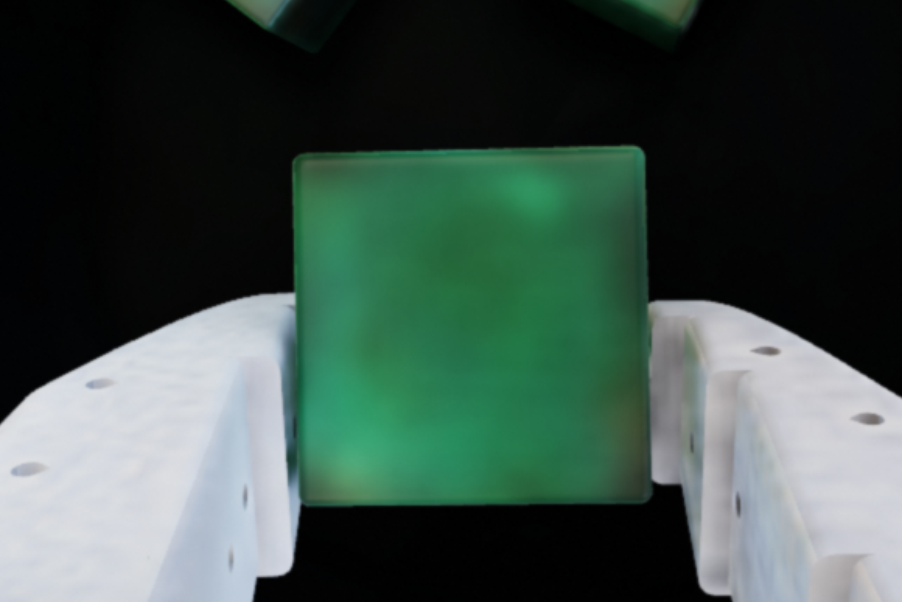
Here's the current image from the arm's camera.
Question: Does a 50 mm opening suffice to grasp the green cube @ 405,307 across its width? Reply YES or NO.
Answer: YES

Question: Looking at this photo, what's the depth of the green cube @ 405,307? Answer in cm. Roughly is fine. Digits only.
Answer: 8

